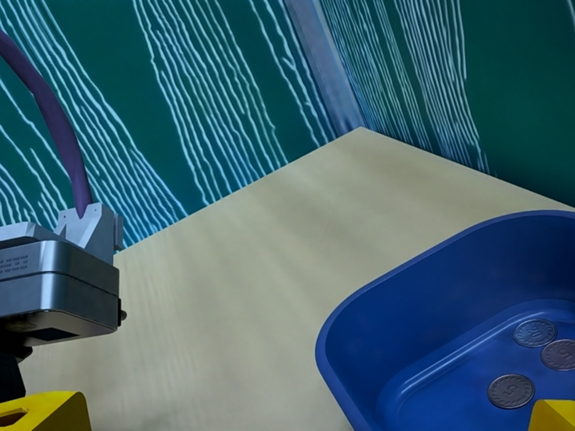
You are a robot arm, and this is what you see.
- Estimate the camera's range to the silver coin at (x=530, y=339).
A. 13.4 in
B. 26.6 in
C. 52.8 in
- A
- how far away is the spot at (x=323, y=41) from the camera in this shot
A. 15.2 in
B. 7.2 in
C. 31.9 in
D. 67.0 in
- C
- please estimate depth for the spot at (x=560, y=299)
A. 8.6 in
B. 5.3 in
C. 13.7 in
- C
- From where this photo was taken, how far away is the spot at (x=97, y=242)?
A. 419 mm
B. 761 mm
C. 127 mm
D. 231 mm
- D
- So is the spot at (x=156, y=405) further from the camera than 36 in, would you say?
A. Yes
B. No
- B
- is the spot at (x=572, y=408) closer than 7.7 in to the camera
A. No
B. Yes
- B
